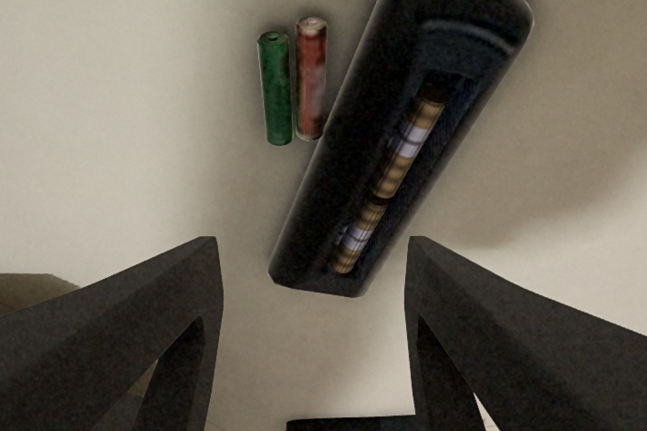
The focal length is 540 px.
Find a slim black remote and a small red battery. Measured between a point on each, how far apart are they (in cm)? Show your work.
Slim black remote: at (414, 27), depth ≈ 16.0 cm
Small red battery: at (305, 56), depth ≈ 17.7 cm
Difference in the image plane ≈ 3.3 cm
Depth difference = 17.7 - 16.0 = 1.7 cm
Straight-line distance = √(difference in the image plane² + depth difference²) = √(3.3² + 1.7²) = 3.7 cm
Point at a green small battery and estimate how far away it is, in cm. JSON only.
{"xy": [278, 92], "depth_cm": 18.7}
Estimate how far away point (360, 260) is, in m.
0.26
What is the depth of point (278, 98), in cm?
18.9
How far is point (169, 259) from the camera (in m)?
0.07
